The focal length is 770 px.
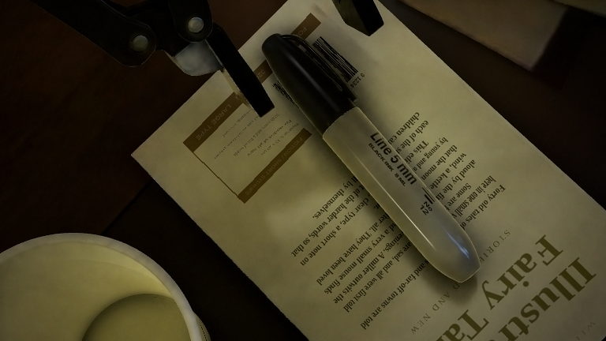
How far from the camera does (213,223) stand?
0.34m

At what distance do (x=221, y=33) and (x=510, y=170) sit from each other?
0.14 m

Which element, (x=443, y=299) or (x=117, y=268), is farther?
(x=443, y=299)

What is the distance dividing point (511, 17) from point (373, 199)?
117 millimetres

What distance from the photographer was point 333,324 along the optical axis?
1.077 feet

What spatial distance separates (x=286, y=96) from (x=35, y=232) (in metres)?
0.14

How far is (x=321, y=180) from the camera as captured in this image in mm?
339

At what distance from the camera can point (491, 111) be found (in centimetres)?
33.2

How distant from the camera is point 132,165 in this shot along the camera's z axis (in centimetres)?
37.0

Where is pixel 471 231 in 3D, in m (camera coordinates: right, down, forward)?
(0.072, 0.026, 0.330)

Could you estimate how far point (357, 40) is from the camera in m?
0.34

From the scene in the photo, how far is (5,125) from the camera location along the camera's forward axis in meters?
0.39

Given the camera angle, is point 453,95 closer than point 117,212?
Yes

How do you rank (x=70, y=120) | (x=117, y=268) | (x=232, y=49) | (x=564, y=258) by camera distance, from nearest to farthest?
(x=232, y=49) → (x=117, y=268) → (x=564, y=258) → (x=70, y=120)

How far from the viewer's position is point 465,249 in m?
0.31

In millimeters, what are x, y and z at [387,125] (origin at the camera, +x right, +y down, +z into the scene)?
(37, -20, 340)
